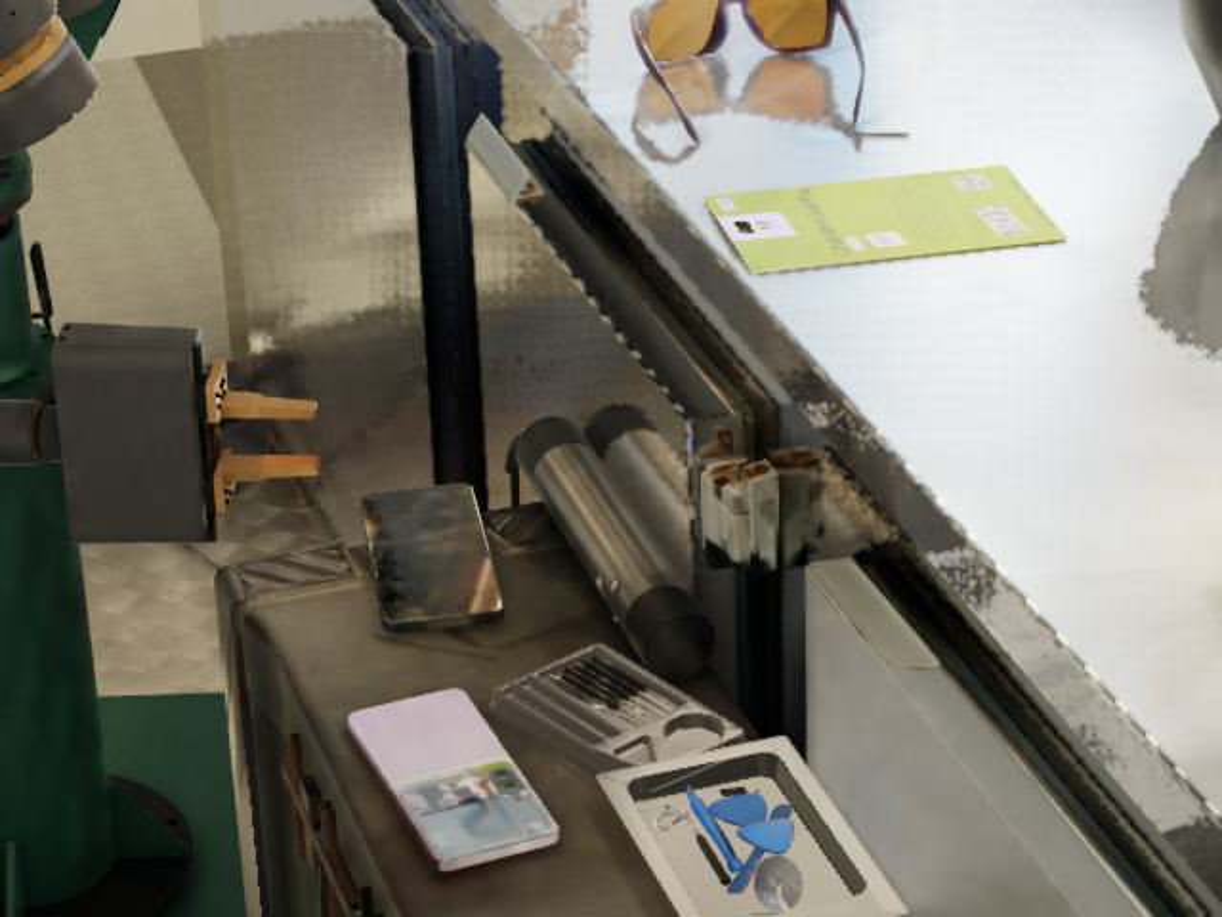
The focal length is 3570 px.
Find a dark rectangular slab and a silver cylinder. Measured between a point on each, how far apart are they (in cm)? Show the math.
Dark rectangular slab: at (445, 537), depth ≈ 225.2 cm
Silver cylinder: at (573, 482), depth ≈ 224.0 cm
Gap across the image ≈ 8.8 cm
Depth gap = 225.2 - 224.0 = 1.2 cm
Total distance = √(gap across the image² + depth gap²) = √(8.8² + 1.2²) = 8.9 cm
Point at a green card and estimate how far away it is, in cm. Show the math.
Position in the image: (877, 213)
Edges: (727, 234), (1036, 202)
Span in pixels = √((1036 - 727)² + (234 - 202)²) = 311 px
True span ≈ 19.3 cm
Distance = focal length · true span / span in pixels = 3570 · 19.3 / 311 = 221.5 cm
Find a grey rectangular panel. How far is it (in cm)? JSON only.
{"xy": [919, 810], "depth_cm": 183.6}
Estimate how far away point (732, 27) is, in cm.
239.4
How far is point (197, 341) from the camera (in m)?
2.247
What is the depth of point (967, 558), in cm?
177.5
